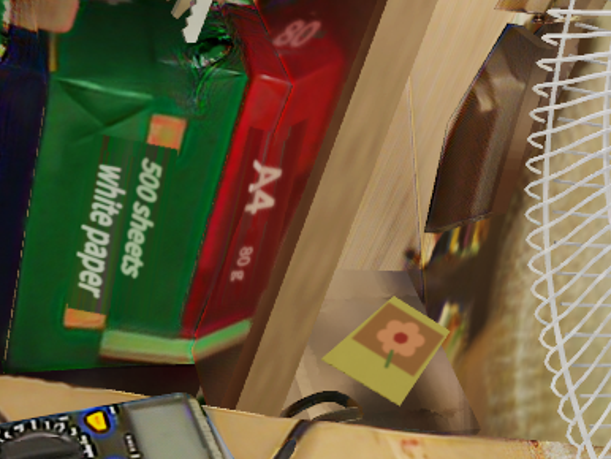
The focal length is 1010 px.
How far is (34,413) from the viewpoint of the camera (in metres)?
0.513

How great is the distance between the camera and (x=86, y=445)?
0.457 m

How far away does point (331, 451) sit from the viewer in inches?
21.89

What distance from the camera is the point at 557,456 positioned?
61.0 cm

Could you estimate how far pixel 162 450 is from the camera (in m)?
0.464

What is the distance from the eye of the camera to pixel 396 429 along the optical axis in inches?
22.98

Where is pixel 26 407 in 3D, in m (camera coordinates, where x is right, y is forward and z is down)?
(-0.140, 0.514, 0.090)

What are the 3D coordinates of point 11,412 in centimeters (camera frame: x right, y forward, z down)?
(-14.6, 50.9, 9.1)

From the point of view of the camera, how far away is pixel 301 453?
1.799 feet

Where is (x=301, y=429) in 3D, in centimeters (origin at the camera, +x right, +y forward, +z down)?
(-0.2, 56.1, 11.2)

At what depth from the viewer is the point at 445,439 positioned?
59.1 centimetres

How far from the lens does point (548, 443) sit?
0.616m
